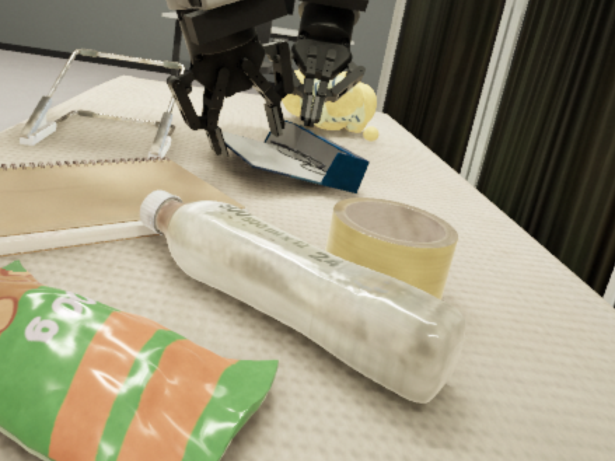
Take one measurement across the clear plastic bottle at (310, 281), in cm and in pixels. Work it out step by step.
Real span ≈ 5.0 cm
Edges: (287, 324), (327, 252)
Span in pixels = √((327 - 287)² + (324 - 252)²) = 82 px
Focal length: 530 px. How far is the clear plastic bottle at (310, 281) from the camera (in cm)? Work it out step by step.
Depth = focal length · real span / span in pixels = 530 · 5.0 / 82 = 32.3 cm
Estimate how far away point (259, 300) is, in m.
0.325
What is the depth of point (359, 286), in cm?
29.2
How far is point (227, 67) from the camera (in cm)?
56.2
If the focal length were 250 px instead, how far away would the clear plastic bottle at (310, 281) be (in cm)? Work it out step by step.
Depth = focal length · real span / span in pixels = 250 · 5.0 / 82 = 15.2 cm
